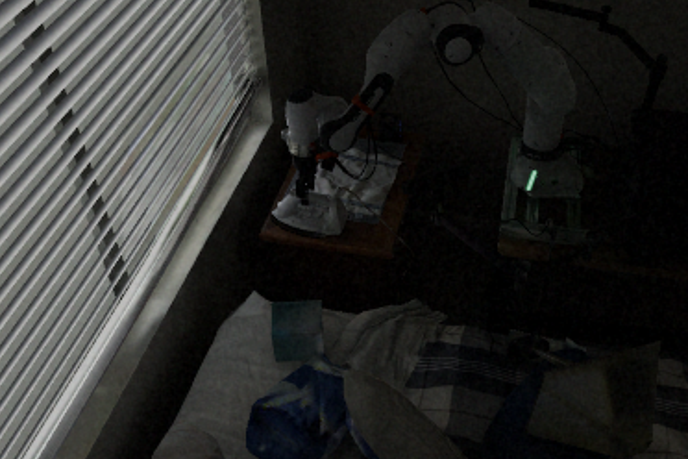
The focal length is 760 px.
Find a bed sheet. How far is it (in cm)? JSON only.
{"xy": [381, 347], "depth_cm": 200.4}
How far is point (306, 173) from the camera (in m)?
2.19
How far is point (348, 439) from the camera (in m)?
1.84
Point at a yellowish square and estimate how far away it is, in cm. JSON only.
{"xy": [566, 400], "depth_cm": 159.6}
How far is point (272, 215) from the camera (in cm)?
238.0
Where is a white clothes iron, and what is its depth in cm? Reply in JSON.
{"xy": [322, 223], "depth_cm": 233.4}
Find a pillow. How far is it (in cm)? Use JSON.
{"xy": [411, 446], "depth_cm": 144.9}
